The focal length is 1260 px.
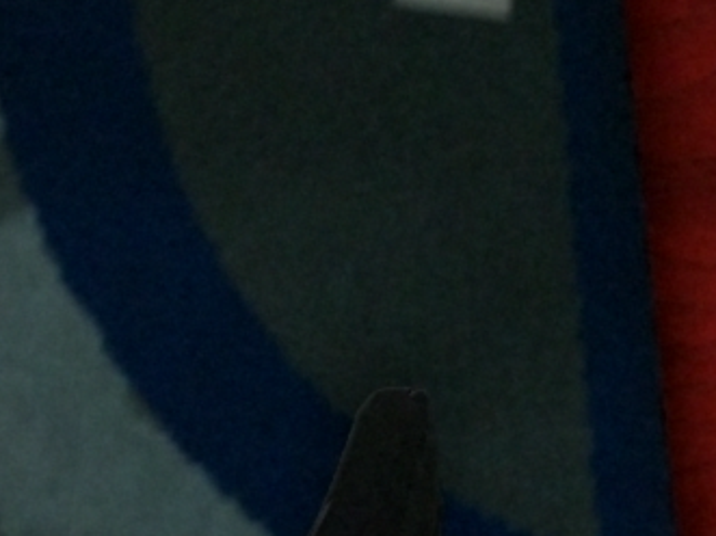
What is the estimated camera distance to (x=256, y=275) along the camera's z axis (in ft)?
0.434

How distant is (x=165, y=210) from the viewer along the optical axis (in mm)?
131

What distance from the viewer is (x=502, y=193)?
13.3 cm

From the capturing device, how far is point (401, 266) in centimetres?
13.3

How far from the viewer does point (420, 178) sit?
13.2cm

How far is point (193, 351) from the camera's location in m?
0.132

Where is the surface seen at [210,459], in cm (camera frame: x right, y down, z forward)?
(-1.5, 2.0, 13.3)

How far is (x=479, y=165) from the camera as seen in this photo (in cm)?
13.2

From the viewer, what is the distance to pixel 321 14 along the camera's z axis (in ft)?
0.429

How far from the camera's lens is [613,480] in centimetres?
13.5
